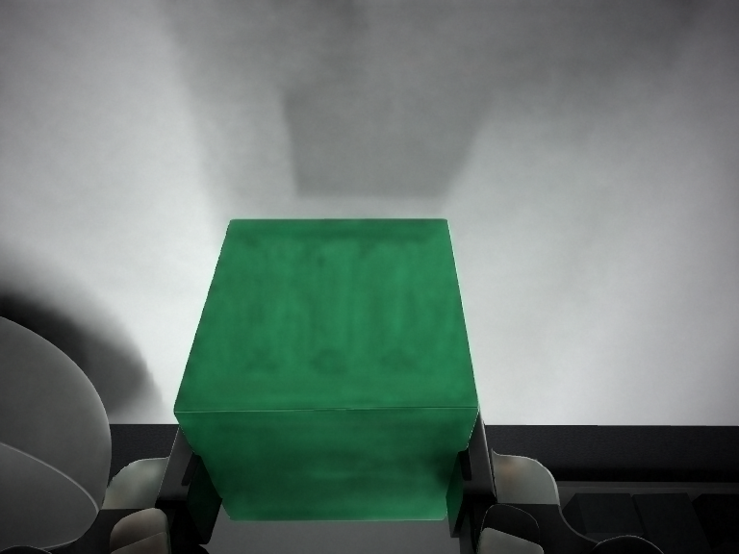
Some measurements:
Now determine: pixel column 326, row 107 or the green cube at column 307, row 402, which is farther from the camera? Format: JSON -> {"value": "pixel column 326, row 107"}
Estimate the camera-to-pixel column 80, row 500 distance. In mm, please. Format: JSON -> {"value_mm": 281}
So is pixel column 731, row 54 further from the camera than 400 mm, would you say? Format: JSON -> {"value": false}
